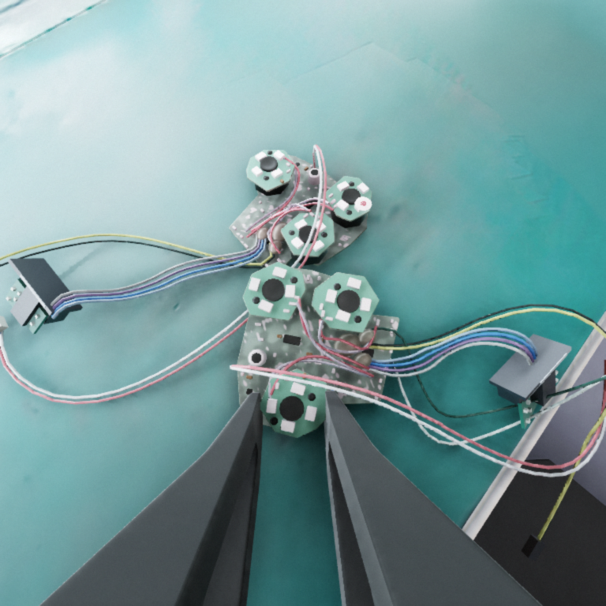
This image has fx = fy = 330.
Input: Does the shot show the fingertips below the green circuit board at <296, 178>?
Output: yes
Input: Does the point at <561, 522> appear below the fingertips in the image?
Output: yes
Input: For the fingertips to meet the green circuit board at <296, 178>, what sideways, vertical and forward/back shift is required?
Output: right: 0.1 in / up: 2.4 in / forward: 2.8 in
